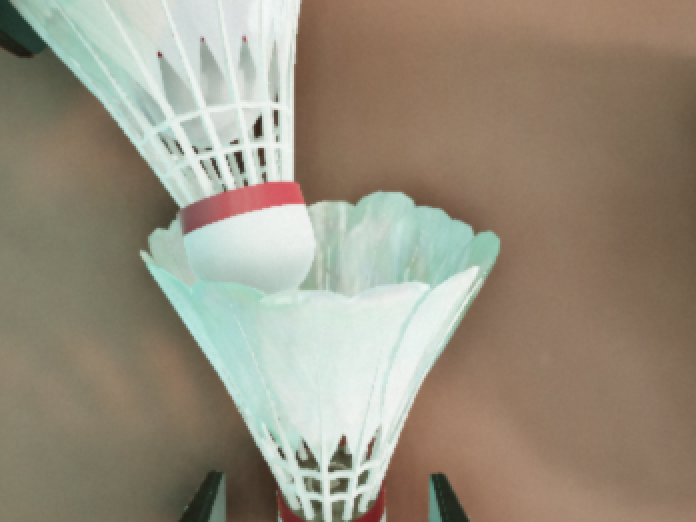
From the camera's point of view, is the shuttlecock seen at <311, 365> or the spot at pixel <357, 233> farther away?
the spot at pixel <357, 233>
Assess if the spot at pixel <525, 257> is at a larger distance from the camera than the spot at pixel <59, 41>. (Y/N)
Y
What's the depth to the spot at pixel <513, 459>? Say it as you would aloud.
one hundred twenty-six millimetres
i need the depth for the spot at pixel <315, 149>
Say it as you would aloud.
one hundred twenty-five millimetres
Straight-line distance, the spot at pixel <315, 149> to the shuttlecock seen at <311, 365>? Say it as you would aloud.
sixty-six millimetres
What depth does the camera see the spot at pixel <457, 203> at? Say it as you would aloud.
one hundred twenty-six millimetres
